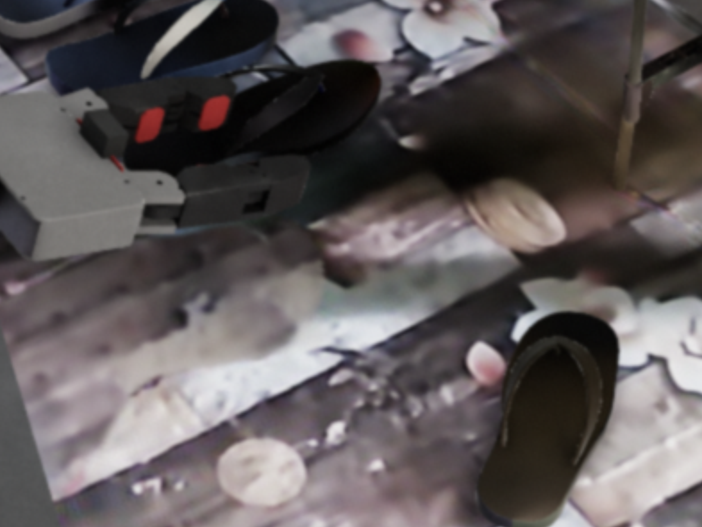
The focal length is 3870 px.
Camera-to-point at (288, 84) range in metres? Just the number.

3.60

How far apart are the dark flip flop at (570, 374) and the point at (699, 47) in real space, point to point in metres? Just the number.

0.34

what is distance of the dark flip flop at (570, 374) to the camera
Give it in metres. Just the number.

3.36

Quick check: how far is the point at (81, 54) from the point at (263, 52) in metres? Just the number.

0.17

